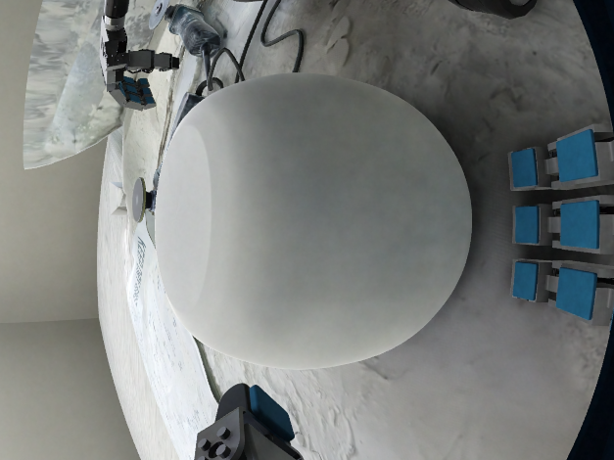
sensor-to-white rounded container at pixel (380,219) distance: 136 mm.
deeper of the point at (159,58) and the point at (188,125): The point at (159,58).
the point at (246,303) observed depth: 134 mm.
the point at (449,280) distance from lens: 175 mm.
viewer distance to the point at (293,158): 129 mm.
